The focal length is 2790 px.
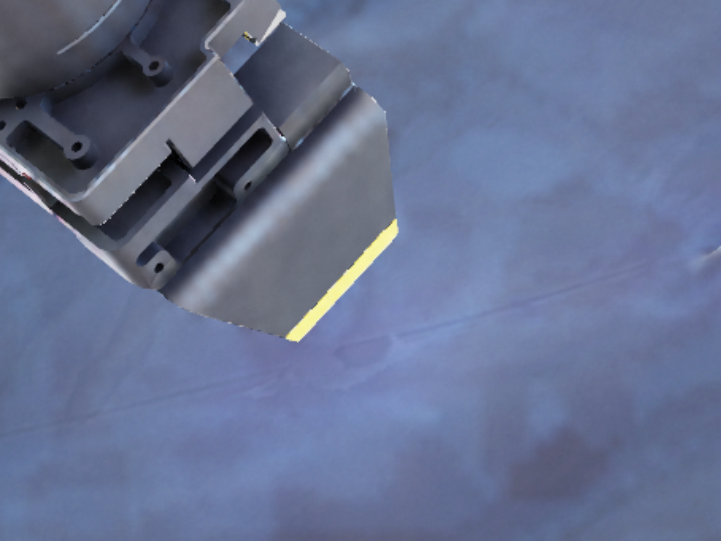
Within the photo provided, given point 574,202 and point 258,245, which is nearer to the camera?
point 258,245

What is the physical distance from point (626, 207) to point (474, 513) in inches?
4.65

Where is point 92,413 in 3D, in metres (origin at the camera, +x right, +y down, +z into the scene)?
(-0.082, 0.044, 0.856)

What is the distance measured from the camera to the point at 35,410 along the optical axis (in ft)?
2.830

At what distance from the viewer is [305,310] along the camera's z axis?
1.979 ft

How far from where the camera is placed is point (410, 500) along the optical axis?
80.6cm

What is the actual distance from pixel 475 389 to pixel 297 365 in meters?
0.060

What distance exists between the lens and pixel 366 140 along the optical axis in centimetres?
58.7

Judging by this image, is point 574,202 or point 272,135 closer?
point 272,135

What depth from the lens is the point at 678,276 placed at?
0.828 metres

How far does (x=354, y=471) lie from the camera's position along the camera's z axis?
81.7cm

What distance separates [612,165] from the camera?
870 millimetres

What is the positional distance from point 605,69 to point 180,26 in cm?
34.7

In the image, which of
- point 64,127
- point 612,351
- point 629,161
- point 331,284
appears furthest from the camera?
point 629,161

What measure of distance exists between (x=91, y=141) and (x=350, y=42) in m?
0.384

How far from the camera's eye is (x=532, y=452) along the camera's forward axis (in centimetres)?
80.3

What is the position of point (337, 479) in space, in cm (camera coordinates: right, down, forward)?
(-0.7, 6.1, 81.6)

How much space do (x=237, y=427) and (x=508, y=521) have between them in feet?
0.311

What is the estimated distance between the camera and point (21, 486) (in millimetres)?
842

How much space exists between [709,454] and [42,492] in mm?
202

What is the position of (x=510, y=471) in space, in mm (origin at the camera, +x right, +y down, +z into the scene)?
(43, 58, 802)

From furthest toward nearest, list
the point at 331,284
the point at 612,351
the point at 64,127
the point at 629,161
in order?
the point at 629,161 > the point at 612,351 > the point at 331,284 > the point at 64,127

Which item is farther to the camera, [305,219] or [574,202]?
[574,202]
